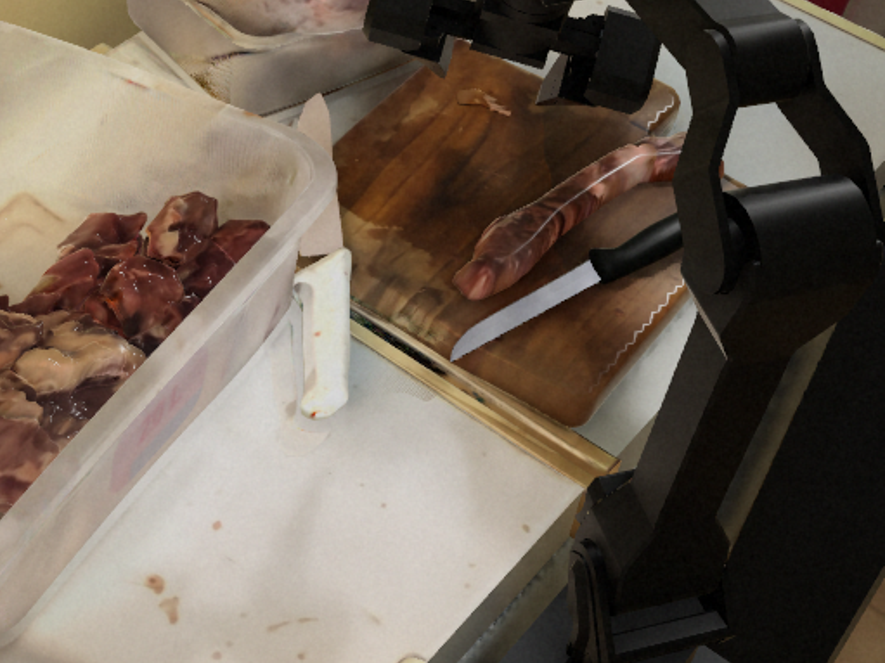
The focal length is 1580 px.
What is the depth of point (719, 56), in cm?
70.7
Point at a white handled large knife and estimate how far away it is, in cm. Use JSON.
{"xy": [324, 395], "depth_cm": 111.1}
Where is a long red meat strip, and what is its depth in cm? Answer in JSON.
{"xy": [489, 267], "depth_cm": 118.2}
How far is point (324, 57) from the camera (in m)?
1.33
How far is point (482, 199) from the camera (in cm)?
126.0
